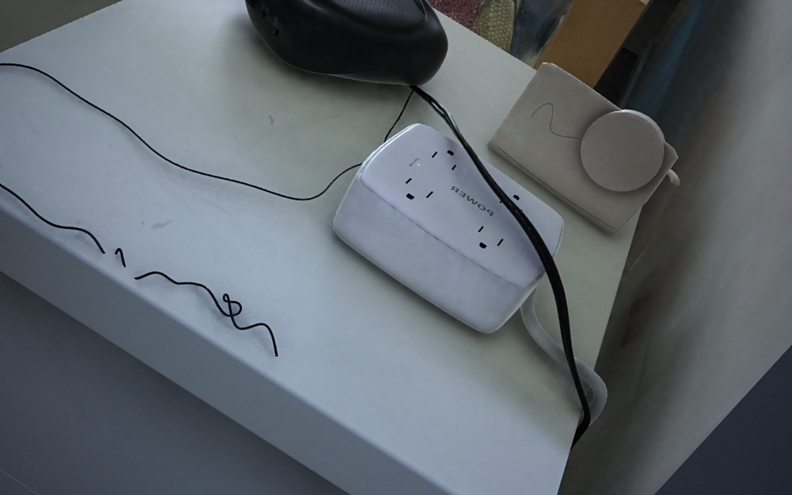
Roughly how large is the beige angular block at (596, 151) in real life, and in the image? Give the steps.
Physical span ≈ 10.8 cm
Edge pixels: (519, 96), (652, 192)
Apparent span = √((652 - 519)² + (192 - 96)²) = 164 px
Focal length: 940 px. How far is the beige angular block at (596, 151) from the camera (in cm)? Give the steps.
Distance from the camera = focal length · physical span / apparent span = 940 · 10.8 / 164 = 61.9 cm
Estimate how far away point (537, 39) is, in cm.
97.7
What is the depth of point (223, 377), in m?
0.415
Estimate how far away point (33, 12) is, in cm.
66.8
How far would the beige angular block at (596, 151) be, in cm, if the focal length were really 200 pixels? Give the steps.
Distance from the camera = focal length · physical span / apparent span = 200 · 10.8 / 164 = 13.2 cm
